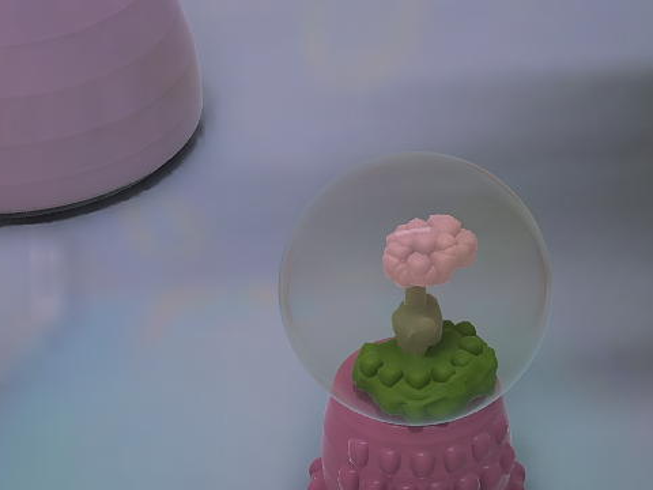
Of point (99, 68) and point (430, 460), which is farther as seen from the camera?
point (99, 68)

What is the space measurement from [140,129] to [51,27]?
30mm

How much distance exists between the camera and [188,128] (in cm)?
52.6

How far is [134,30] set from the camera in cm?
50.8

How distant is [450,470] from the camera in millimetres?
409

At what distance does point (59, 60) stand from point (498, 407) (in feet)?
0.436

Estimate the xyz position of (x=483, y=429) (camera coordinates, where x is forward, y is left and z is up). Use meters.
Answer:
(0.411, -0.026, -0.030)

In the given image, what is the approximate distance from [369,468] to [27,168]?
124 mm

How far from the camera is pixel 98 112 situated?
503mm

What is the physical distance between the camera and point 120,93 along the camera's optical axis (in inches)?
19.89

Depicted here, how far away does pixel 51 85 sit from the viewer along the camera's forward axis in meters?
0.497

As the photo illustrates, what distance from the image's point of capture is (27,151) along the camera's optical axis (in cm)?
49.9

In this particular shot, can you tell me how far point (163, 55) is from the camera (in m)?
0.515

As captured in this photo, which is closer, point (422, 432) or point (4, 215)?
point (422, 432)

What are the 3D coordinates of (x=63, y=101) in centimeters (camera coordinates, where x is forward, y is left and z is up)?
(49.9, 5.3, 2.9)

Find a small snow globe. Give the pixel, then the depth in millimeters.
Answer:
(427, 338), 387 millimeters
